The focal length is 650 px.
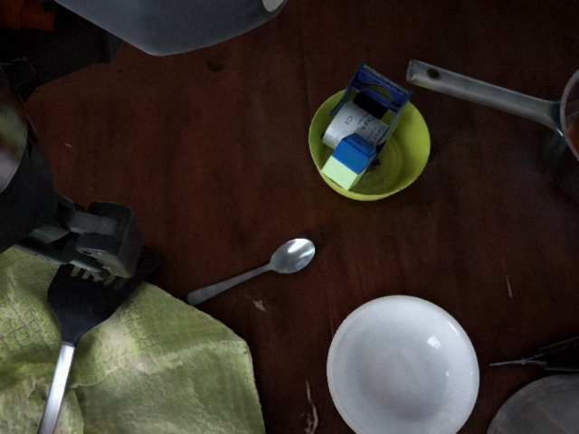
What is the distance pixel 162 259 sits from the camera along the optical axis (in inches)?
25.25

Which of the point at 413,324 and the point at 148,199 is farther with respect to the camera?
the point at 148,199

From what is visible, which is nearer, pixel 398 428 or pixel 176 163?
pixel 398 428

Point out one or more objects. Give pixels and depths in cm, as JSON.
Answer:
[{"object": "white bowl", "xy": [402, 360], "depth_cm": 61.5}, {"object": "metal saucepan", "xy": [519, 105], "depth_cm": 61.3}, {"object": "metal spoon", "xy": [294, 251], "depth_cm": 64.2}, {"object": "blue packaging", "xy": [368, 108], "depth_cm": 64.9}, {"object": "spatula", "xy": [62, 295], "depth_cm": 57.4}]

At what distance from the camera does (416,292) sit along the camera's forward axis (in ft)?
2.10

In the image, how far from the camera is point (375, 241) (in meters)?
0.65

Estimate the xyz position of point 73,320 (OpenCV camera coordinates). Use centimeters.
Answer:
(-18.9, 9.1, 56.9)

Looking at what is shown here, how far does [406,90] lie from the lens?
0.61 m

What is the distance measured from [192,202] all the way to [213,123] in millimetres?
92

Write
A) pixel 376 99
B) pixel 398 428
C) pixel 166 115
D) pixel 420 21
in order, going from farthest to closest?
pixel 420 21 > pixel 166 115 > pixel 376 99 > pixel 398 428

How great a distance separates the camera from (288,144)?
685 mm

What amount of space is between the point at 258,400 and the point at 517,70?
0.45 m

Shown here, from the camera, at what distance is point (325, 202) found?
666 millimetres

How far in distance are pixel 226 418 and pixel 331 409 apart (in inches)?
3.89

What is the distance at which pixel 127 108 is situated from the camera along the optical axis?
0.69m

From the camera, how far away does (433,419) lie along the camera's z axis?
0.59 meters

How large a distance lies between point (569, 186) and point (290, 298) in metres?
0.30

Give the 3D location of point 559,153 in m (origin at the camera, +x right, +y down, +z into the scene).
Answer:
(0.265, -0.063, 0.636)
